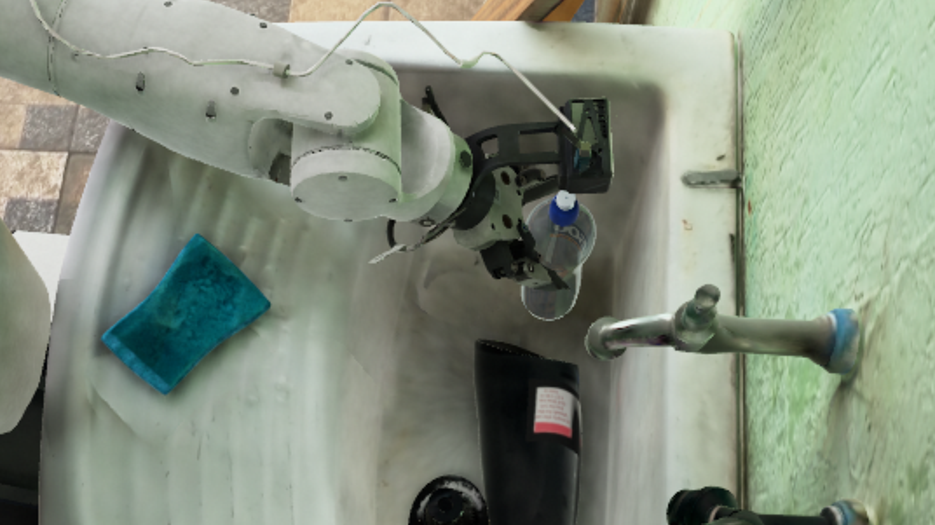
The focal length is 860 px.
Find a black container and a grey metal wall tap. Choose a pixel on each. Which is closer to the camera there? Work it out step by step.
Black container: at (527, 398), depth: about 79.4 cm
Grey metal wall tap: at (841, 347), depth: about 40.4 cm
Depths: 40.4 < 79.4
Closer: grey metal wall tap
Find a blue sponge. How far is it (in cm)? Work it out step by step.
Location: (196, 318)
Edge pixels: (132, 371), (237, 266)
Apparent span = sqrt((237 - 132)^2 + (371 - 266)^2) = 148 px
Actual span: about 11.6 cm
Depth = focal length * actual span / apparent span = 860 * 11.6 / 148 = 67.4 cm
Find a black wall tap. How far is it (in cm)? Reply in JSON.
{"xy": [848, 518], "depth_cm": 37.5}
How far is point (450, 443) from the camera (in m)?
0.89
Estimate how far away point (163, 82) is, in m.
0.55
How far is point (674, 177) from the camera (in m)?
0.64
